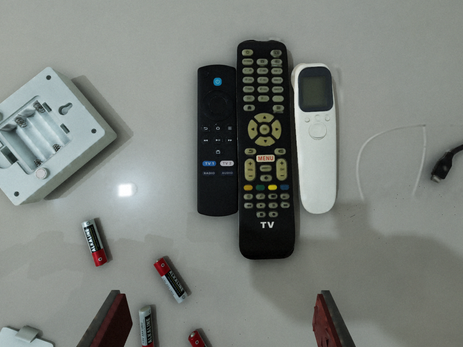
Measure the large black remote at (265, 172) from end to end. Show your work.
Real span ≈ 20.7 cm
Edges: (263, 41), (267, 259)
Span in pixels = √((267 - 263)² + (259 - 41)²) = 218 px
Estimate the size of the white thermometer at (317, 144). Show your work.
Real span ≈ 13.5 cm
Edges: (310, 63), (323, 213)
Span in pixels = √((323 - 310)² + (213 - 63)²) = 151 px
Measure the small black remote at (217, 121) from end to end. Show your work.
Real span ≈ 14.3 cm
Edges: (217, 64), (217, 216)
Span in pixels = 216 - 64 = 152 px
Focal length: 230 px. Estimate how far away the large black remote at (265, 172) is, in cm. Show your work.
Distance = focal length · real span / span in pixels = 230 · 20.7 / 218 = 21.8 cm
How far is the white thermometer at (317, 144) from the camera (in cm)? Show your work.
Distance = focal length · real span / span in pixels = 230 · 13.5 / 151 = 20.6 cm
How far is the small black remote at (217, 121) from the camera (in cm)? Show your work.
Distance = focal length · real span / span in pixels = 230 · 14.3 / 152 = 21.6 cm
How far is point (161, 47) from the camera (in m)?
0.235
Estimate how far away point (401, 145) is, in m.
0.235
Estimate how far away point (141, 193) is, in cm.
22.5
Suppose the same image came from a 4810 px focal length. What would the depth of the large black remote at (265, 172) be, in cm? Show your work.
Distance = focal length · real span / span in pixels = 4810 · 20.7 / 218 = 456.7 cm
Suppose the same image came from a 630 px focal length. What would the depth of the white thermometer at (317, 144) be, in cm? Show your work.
Distance = focal length · real span / span in pixels = 630 · 13.5 / 151 = 56.3 cm
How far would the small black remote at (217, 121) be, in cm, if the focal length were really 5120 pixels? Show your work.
Distance = focal length · real span / span in pixels = 5120 · 14.3 / 152 = 481.7 cm
